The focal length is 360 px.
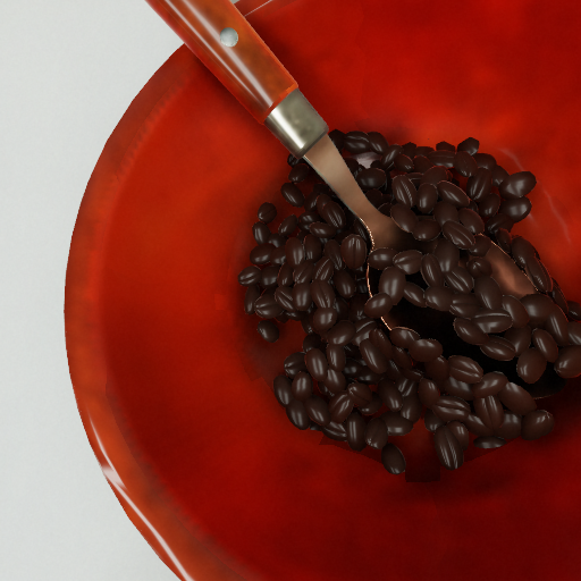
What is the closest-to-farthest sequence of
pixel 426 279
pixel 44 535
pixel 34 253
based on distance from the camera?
1. pixel 426 279
2. pixel 44 535
3. pixel 34 253

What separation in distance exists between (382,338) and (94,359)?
75 millimetres

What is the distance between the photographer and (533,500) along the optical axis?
0.268ft

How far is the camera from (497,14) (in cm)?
9.8

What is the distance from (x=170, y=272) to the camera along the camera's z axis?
0.371 feet

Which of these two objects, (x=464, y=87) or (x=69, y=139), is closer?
(x=464, y=87)

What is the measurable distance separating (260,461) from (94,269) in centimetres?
6.6

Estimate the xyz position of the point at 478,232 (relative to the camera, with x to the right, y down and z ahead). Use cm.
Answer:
(5.3, -1.7, 10.3)

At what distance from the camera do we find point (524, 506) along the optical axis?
82mm

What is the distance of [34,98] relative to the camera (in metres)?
0.199

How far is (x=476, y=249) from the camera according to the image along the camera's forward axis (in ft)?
0.335

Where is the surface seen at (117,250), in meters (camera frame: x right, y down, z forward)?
(-0.047, -0.011, 0.098)

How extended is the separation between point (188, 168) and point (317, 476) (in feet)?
0.323

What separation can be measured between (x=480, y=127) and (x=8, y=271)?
206 mm

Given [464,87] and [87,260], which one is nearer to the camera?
[87,260]

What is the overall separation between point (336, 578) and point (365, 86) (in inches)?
5.32

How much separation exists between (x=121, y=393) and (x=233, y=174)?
0.079 m

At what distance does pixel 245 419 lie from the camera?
0.106m

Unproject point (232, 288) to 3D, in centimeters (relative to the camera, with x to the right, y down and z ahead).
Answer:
(-2.1, -0.1, 12.9)

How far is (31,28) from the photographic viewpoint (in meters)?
0.216

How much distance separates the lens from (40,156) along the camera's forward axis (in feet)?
0.612

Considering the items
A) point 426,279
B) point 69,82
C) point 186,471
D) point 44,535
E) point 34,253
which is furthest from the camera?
point 69,82
